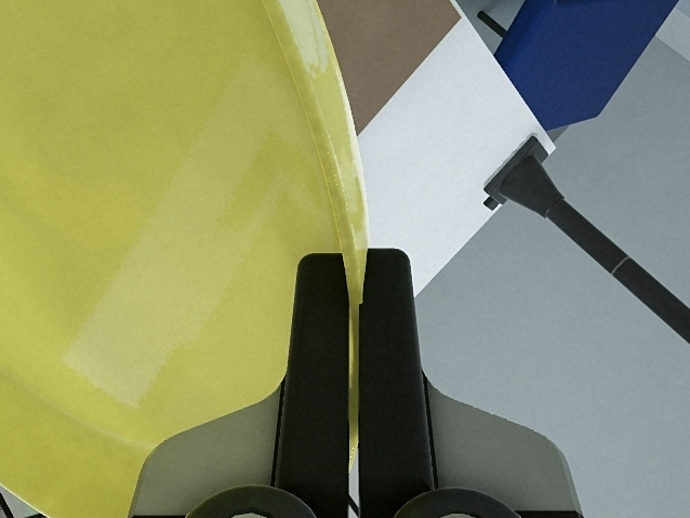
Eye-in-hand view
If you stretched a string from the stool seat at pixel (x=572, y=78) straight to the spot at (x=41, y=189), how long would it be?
163.7 cm
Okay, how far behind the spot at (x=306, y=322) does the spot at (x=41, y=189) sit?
6.2 cm
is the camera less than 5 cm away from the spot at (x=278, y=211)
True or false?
False
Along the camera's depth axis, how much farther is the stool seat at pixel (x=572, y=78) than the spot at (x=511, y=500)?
157.2 cm
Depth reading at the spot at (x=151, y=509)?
6.6 cm
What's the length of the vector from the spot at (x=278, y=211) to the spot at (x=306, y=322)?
3.2 cm
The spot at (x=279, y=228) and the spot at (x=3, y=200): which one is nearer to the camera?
The spot at (x=279, y=228)
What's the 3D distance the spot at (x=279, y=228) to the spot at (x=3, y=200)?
7.3 cm
